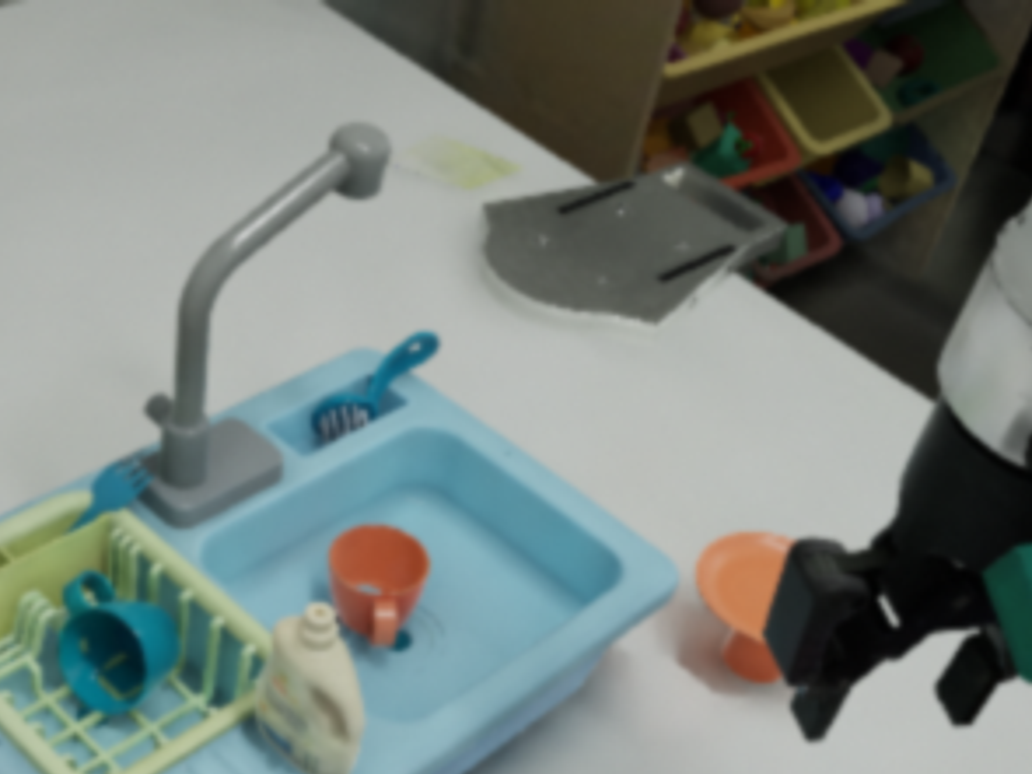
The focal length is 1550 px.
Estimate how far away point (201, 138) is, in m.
1.353
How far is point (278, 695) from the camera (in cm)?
72.1
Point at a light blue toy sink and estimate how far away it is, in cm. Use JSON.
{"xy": [460, 481], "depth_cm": 96.4}
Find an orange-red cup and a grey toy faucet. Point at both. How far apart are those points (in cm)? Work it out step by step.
Orange-red cup: pixel (379, 558), depth: about 92.4 cm
Grey toy faucet: pixel (208, 460), depth: about 86.0 cm
Difference in the image plane: about 11.1 cm
Depth difference = 92.4 - 86.0 = 6.4 cm
Distance = sqrt(difference in the image plane^2 + depth difference^2) = sqrt(11.1^2 + 6.4^2) = 12.8 cm
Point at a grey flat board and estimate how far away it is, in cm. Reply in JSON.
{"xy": [641, 250], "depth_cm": 126.4}
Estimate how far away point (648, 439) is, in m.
1.122
